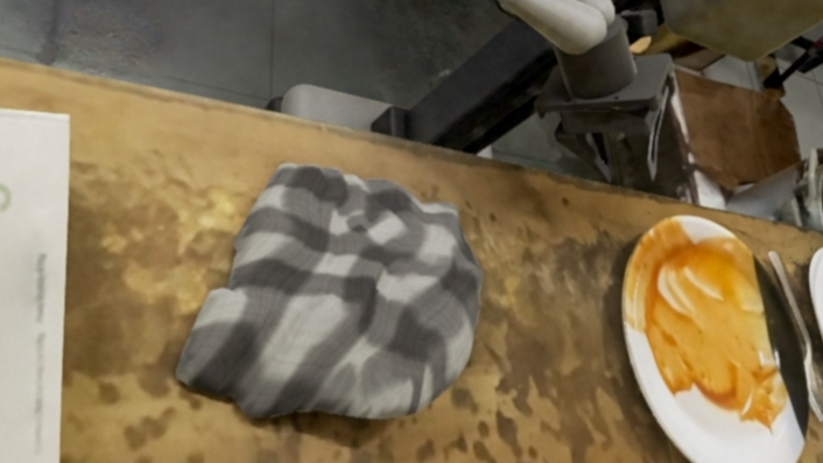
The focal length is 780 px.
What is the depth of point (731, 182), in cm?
213.9
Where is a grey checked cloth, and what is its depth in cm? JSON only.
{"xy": [299, 286], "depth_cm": 51.7}
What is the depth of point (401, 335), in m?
0.52
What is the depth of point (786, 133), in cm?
244.0
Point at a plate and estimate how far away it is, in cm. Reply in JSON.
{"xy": [705, 381], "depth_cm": 76.4}
